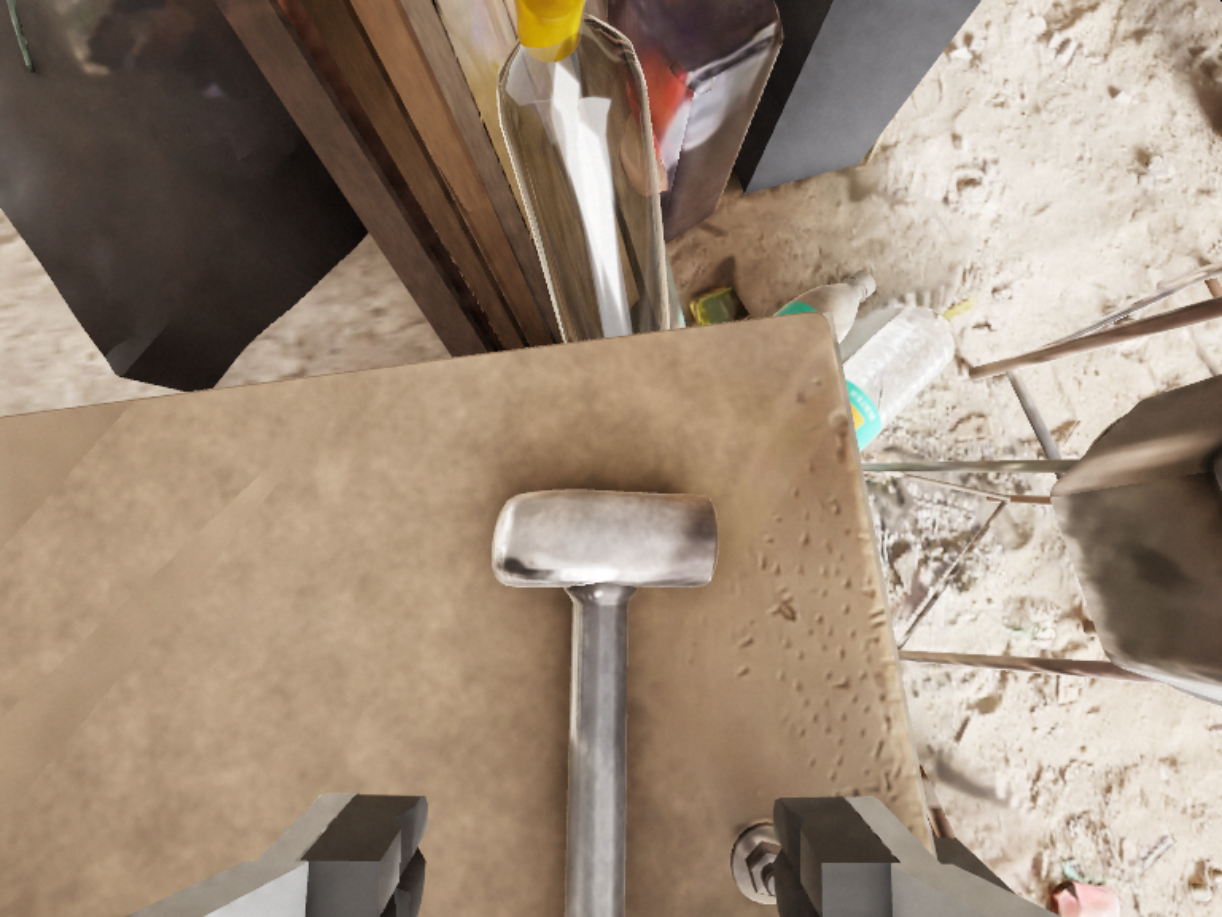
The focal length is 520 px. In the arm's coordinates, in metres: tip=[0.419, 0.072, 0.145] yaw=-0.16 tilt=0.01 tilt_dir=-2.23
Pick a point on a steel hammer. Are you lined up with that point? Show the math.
Steel hammer: pixel (549, 524)
Going straight down, the gripper lands at: (601, 653)
Error right in the picture: about -0.018 m
Error up in the picture: about 0.044 m
Picture right, in the arm's axes = (cos(yaw), sin(yaw)) = (cos(-0.16), sin(-0.16)) = (0.987, -0.159)
Picture up, in the arm's axes = (-sin(yaw), cos(yaw)) = (0.159, 0.987)
Move = error right * picture right + error up * picture up = -0.018 * (0.987, -0.159) + 0.044 * (0.159, 0.987) = (-0.011, 0.046) m
Target = tip + move = (0.419, 0.072) + (-0.011, 0.046) = (0.408, 0.118) m
Distance to move = sqrt((-0.011)^2 + 0.046^2) = 0.047 m
Lined up (within 0.02 m)? 0.047 >= 0.02, so no
